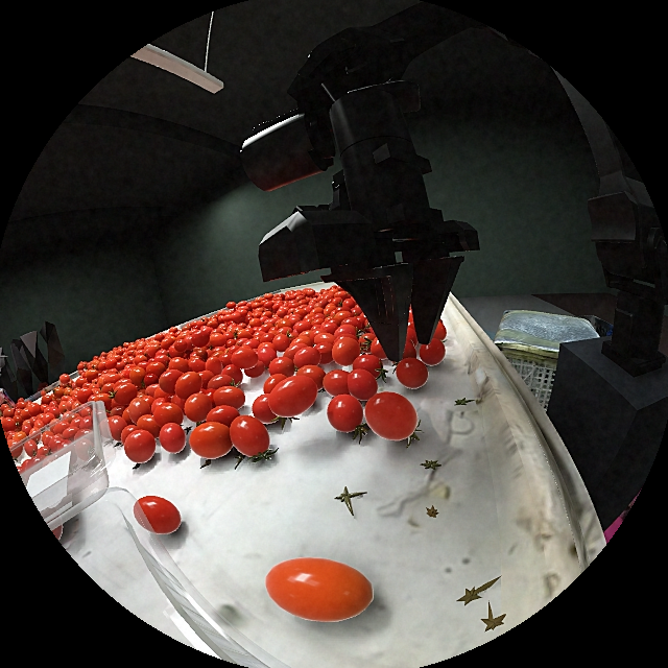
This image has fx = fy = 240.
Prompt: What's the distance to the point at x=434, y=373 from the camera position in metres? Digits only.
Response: 0.202

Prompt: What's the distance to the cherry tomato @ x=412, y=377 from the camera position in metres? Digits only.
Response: 0.174

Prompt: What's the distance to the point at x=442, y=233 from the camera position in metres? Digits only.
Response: 0.178

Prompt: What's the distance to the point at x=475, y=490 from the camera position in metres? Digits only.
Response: 0.082

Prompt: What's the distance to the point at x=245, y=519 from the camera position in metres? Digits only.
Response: 0.090

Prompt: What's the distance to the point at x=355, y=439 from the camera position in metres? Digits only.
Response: 0.142

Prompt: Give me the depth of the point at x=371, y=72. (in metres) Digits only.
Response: 0.099

